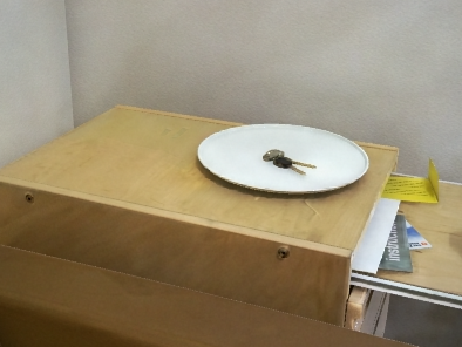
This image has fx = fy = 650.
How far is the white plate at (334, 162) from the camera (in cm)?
101.5
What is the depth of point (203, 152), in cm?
102.5
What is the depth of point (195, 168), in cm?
100.9
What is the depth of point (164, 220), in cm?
85.9
